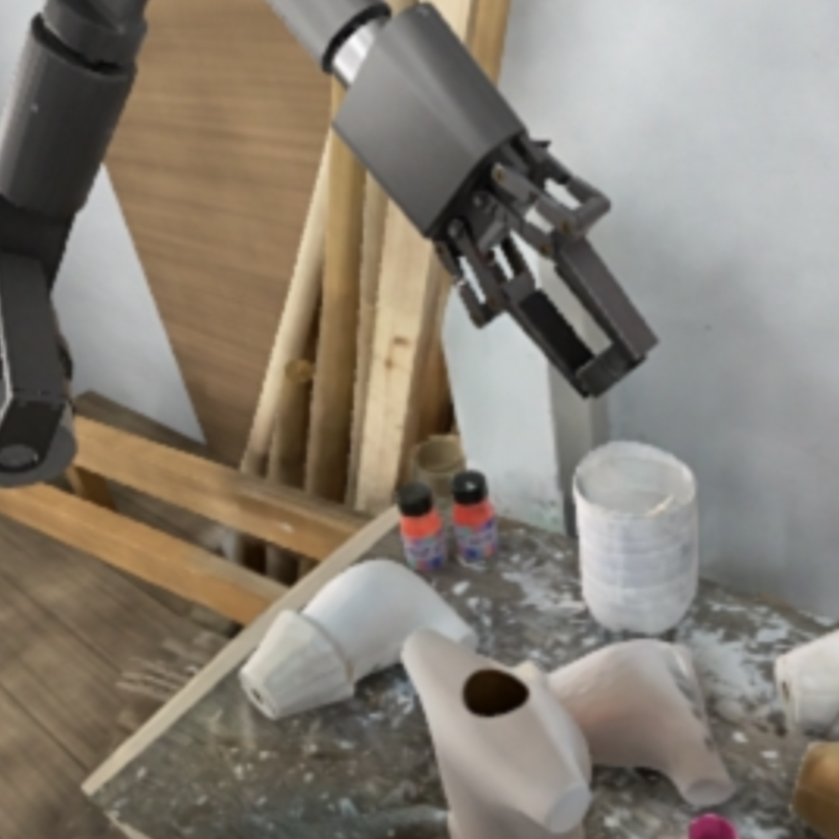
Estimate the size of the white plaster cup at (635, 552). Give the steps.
Physical size ≈ 15.8 cm
Endpoints: (635, 442), (635, 631)
Size in the image = 631 - 442 = 189 px
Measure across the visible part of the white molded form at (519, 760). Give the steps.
Physical size ≈ 8.7 cm
Endpoints: (441, 782), (585, 742)
Size in the image = √((585 - 441)² + (782 - 742)²) = 149 px
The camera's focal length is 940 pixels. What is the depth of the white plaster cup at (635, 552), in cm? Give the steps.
Distance from the camera = focal length × physical size / size in the image = 940 × 15.8 / 189 = 78.6 cm
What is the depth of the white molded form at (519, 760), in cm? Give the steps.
Distance from the camera = focal length × physical size / size in the image = 940 × 8.7 / 149 = 54.9 cm
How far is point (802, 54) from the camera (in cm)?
85.1
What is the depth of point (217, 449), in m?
2.036
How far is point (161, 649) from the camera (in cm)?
157.4
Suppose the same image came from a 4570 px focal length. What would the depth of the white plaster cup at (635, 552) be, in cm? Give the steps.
Distance from the camera = focal length × physical size / size in the image = 4570 × 15.8 / 189 = 382.0 cm
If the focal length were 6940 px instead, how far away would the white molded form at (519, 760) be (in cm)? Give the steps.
Distance from the camera = focal length × physical size / size in the image = 6940 × 8.7 / 149 = 405.2 cm
